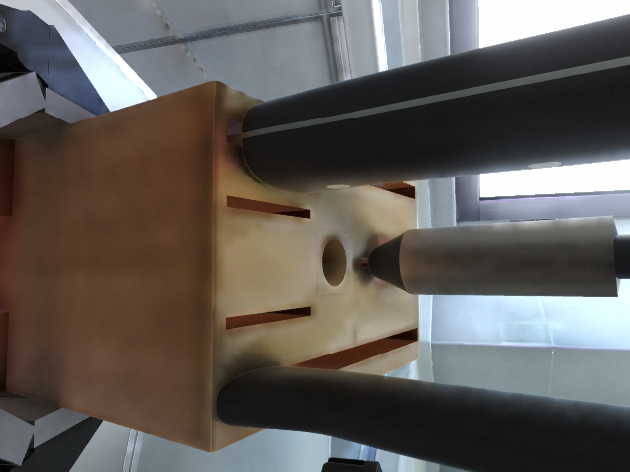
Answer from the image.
Compared with pixel <454, 375>, is the knife located at <406, 416> farther from the camera? (yes/no) -> no
Is pixel <428, 201> in front of pixel <230, 24>, as seen from the camera? (yes/no) -> no
What's the camera depth reading for pixel <5, 396>? Use millimetres. -> 126
Checking: how far is pixel <459, 448> from my camera right now? Use millimetres. -> 67
Can you tell how far pixel <364, 122> is from the camera? Use millimetres. -> 80
How far into the scene is pixel <118, 459>, counting from the camera? Use millimetres. -> 363
